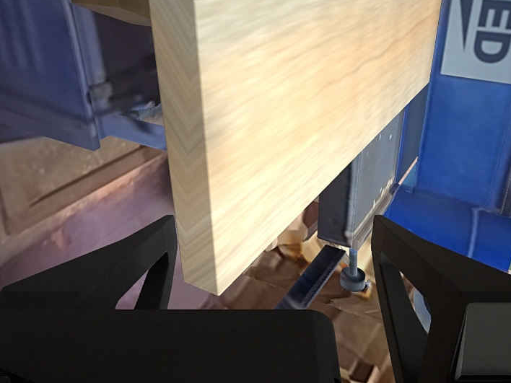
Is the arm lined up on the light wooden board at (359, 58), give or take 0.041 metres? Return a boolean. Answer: False
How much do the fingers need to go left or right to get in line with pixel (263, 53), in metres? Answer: Left: 0.006 metres
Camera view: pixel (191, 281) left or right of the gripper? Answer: Left
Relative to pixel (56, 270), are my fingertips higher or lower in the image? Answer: Higher
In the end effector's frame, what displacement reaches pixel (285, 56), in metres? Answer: Right: 0.006 metres; up: 0.029 metres; forward: 0.122 metres
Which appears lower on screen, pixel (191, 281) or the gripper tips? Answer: Pixel (191, 281)
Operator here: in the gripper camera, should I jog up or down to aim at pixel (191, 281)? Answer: Down
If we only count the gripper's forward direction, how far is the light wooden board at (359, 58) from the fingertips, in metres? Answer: 0.222 metres
